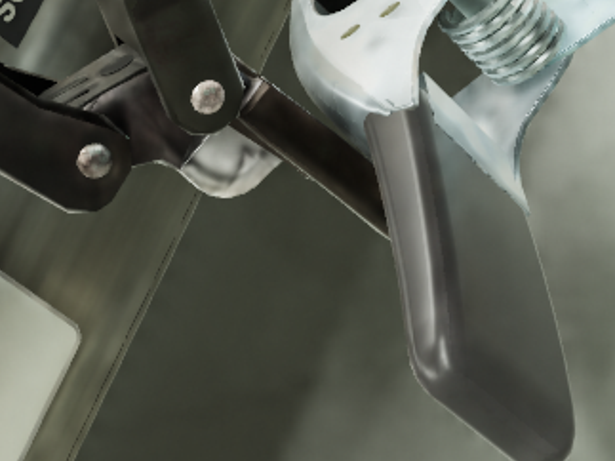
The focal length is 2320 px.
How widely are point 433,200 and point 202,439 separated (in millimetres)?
240

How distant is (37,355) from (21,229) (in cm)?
2.2

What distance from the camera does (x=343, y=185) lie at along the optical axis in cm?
35.5

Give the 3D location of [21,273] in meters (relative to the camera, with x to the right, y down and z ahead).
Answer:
(-0.049, 0.007, 0.402)

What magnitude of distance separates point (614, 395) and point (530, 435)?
5.63 inches

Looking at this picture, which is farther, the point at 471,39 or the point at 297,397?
the point at 297,397

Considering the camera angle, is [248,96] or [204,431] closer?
[248,96]

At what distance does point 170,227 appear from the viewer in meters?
0.422

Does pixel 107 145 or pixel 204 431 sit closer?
pixel 107 145

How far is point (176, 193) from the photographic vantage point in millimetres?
424

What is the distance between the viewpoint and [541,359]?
12.01 inches

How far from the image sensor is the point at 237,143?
35.1 centimetres

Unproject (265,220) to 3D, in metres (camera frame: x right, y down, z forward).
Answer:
(-0.011, -0.003, 0.586)

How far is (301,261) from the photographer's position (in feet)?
1.832

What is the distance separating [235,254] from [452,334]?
0.982ft

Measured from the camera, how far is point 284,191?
58.8cm

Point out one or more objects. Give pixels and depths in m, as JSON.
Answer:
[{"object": "silver black spring clamp", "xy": [478, 330], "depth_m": 0.294}]

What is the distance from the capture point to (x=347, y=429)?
0.497m
